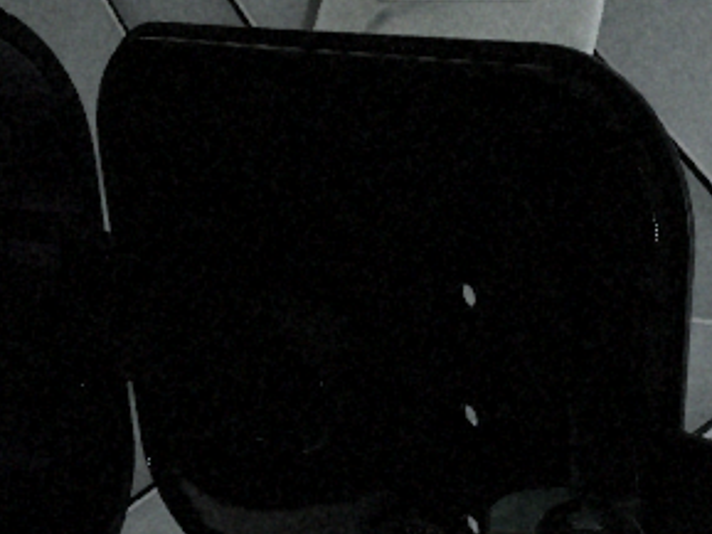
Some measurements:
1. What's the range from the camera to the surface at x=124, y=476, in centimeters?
27.3
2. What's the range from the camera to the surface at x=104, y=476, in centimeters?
27.4
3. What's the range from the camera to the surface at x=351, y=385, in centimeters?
20.2
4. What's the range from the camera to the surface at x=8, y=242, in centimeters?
26.9
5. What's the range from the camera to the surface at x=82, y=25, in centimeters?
53.8
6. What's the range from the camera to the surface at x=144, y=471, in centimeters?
42.8
